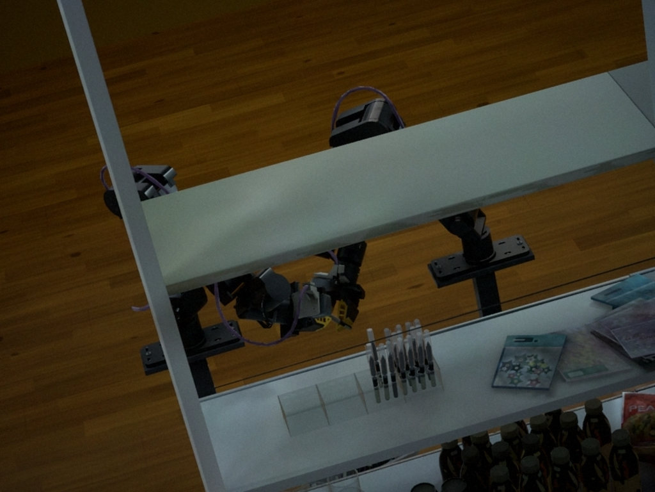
Find the distance between the brown bottle at (592,462) and the camera. Answer in centimeters. No need to be exact. 343
What is the direct line distance between the spot at (444,467) and the brown bottle at (592,462)? Answer in centimeters. No need to be exact. 30
What is the depth value of the spot at (477,437)? Answer in centimeters. No need to be exact. 351
Estimate the camera's range to the spot at (332,139). Answer in centimeters. No need to be exact. 351
What's the distance from my viewpoint to the spot at (615,473)? Answer in centimeters. No need to be exact. 346
Taking 170 cm as the threshold, is the spot at (522,439) beyond it from the camera? True or false? True.
depth from camera for the spot at (527,485)
Answer in centimeters. No need to be exact. 342
